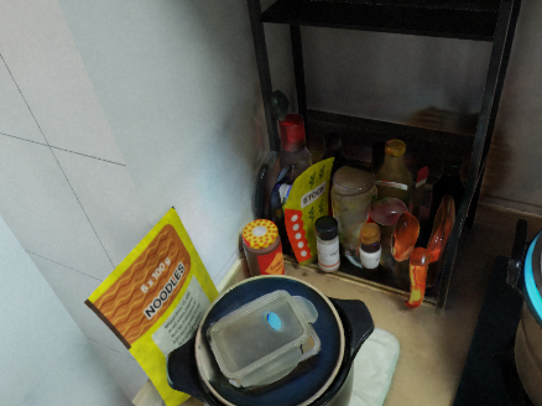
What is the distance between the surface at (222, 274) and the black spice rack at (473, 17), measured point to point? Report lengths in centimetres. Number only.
54.9
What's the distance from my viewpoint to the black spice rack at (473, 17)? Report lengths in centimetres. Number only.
64.9
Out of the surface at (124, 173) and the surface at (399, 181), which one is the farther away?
surface at (399, 181)
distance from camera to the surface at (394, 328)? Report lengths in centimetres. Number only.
80.5
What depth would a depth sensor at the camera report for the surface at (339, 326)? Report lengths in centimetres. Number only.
64.9
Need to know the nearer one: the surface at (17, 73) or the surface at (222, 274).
surface at (17, 73)
